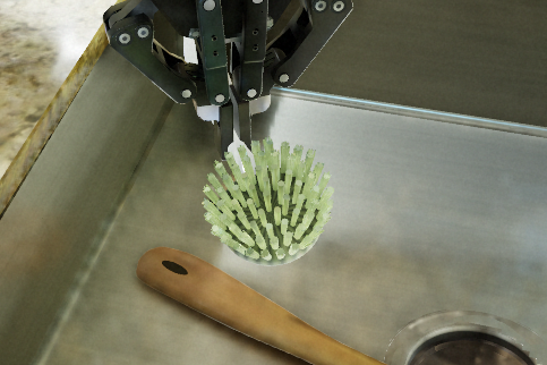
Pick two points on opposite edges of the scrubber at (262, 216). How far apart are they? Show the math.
Actual size ≈ 6.5 cm
Edges: (250, 262), (284, 141)
Size in the image = √((284 - 250)² + (262 - 141)²) = 126 px
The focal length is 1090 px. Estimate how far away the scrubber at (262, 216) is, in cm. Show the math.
Depth = focal length × actual size / size in the image = 1090 × 6.5 / 126 = 56.2 cm
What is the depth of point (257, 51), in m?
0.560
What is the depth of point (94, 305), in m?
0.745
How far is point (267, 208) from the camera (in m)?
0.565
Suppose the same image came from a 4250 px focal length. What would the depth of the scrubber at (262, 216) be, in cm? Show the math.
Depth = focal length × actual size / size in the image = 4250 × 6.5 / 126 = 219.2 cm
